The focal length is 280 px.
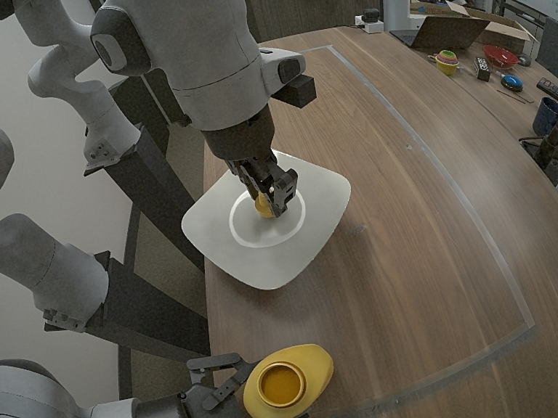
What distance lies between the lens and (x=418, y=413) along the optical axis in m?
0.256

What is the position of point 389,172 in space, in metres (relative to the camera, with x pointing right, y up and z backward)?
(0.210, 0.070, -0.494)

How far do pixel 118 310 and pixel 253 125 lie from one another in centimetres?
47.5

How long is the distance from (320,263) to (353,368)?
16.8cm

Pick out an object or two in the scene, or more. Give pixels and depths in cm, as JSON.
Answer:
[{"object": "laptop", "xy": [470, 30], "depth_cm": 74.3}, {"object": "yellow mustard bottle", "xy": [278, 374], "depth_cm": 19.4}, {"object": "white power strip", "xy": [373, 28], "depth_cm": 90.2}, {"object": "nested cups", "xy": [446, 67], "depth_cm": 72.4}]

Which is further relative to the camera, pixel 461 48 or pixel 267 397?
pixel 461 48

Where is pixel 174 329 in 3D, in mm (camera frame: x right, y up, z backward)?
(-286, -329, -665)

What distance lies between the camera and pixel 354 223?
447 millimetres

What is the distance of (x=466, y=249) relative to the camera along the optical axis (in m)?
0.371

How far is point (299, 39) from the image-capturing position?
986mm

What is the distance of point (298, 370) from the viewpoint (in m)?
0.194

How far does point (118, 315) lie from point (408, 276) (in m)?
0.542

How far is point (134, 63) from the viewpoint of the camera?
19.3 centimetres

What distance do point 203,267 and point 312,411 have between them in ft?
3.696

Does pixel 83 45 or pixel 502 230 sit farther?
pixel 83 45

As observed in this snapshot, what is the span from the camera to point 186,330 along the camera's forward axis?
731 millimetres

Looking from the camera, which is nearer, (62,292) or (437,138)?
(62,292)

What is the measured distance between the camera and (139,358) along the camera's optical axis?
1.199 m
